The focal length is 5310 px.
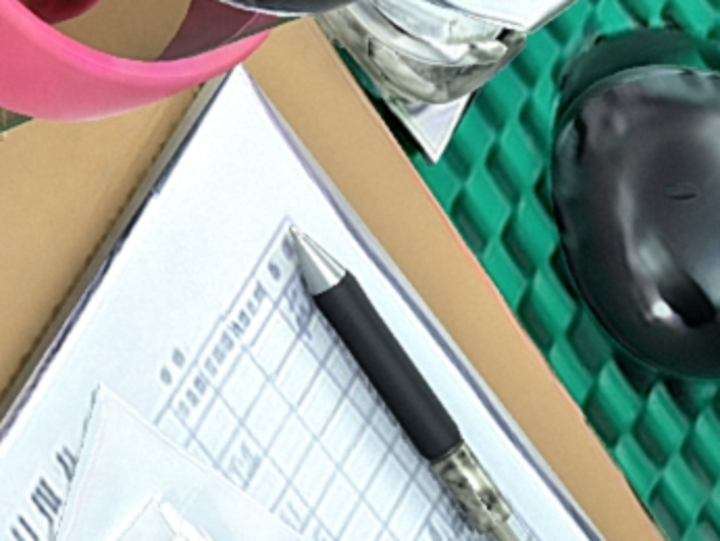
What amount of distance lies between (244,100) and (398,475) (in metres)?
0.081

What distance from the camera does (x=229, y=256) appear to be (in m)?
1.041

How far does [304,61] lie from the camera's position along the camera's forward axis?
1.088 meters

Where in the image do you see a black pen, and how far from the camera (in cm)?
[336,294], 105.0 cm

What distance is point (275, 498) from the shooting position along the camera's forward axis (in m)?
1.032

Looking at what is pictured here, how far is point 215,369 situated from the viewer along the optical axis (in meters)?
1.029

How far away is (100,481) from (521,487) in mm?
123

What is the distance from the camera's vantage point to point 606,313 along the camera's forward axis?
114.0 centimetres

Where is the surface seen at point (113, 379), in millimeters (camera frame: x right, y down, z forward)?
(-47, 21, 1007)

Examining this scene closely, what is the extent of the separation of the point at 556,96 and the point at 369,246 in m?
0.100

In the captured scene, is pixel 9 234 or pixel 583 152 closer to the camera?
pixel 9 234

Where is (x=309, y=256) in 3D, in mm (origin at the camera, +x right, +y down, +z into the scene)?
(-10, -3, 1050)

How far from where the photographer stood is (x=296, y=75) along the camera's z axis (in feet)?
3.559

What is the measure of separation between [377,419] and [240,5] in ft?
0.921

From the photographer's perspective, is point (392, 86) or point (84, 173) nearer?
point (84, 173)

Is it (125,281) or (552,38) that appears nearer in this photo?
(125,281)

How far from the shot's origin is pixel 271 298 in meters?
1.047

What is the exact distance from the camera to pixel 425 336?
3.537 feet
